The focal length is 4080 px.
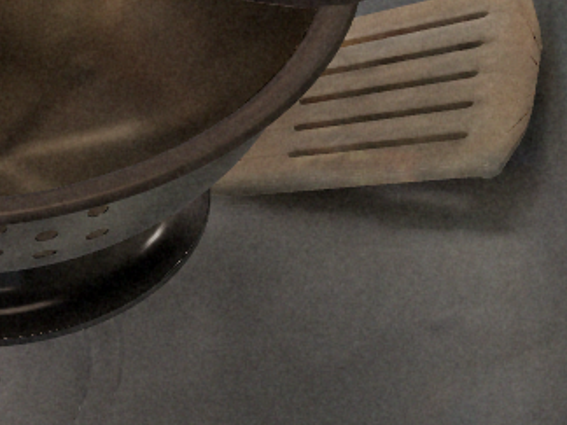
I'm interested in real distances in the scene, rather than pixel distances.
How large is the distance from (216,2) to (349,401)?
0.072 meters

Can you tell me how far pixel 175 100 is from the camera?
0.547 m

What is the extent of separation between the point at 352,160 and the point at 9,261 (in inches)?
4.87

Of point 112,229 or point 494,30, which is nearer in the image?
point 112,229

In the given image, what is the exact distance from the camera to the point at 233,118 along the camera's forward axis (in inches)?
19.66

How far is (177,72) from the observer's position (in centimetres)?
55.1

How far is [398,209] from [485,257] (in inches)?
0.69

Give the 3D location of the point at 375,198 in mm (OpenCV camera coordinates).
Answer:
(14, -2, 626)

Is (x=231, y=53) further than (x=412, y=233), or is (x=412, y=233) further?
(x=412, y=233)

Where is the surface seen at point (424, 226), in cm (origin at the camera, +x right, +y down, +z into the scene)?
(2.1, 0.2, 62.1)

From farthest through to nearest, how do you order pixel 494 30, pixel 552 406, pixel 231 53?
pixel 494 30 → pixel 552 406 → pixel 231 53

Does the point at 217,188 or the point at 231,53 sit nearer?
the point at 231,53

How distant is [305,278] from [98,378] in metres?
0.035

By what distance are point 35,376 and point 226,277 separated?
0.107 feet

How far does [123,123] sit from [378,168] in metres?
0.078

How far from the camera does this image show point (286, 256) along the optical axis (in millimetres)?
617

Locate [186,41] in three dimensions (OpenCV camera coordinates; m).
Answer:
(-0.013, -0.023, 0.553)

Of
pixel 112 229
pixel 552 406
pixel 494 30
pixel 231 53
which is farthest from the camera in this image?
pixel 494 30

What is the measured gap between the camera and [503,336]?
0.602 meters

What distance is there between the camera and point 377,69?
63.4 cm

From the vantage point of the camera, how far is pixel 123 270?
0.535 meters

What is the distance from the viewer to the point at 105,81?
554 millimetres

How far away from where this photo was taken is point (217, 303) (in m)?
0.611
